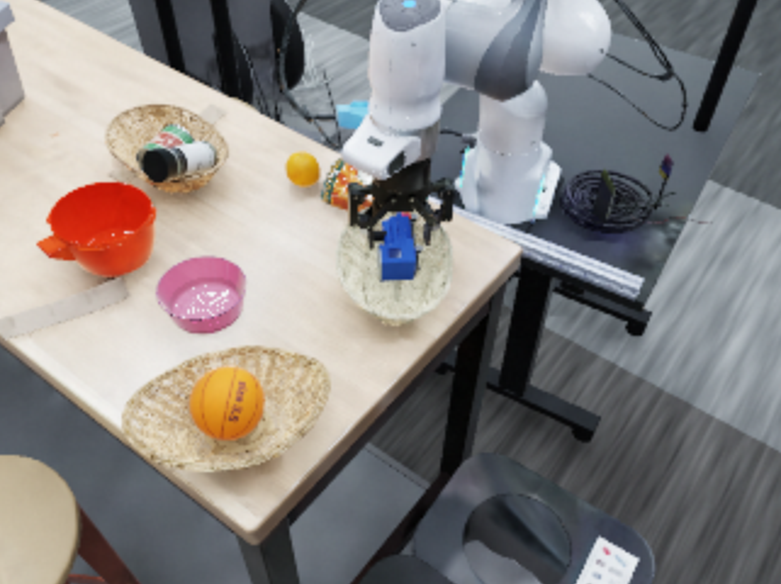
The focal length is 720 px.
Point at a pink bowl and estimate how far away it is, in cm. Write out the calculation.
Pixel: (208, 283)
Edges: (156, 295), (245, 295)
Size in pixels = 245 − 156 = 89 px
Real size ≈ 11.8 cm
Depth = focal length × real size / size in pixels = 720 × 11.8 / 89 = 95.5 cm
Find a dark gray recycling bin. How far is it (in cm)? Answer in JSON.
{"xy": [590, 575], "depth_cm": 125.1}
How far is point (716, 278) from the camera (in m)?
2.55
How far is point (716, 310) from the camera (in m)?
2.44
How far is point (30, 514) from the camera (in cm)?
113.1
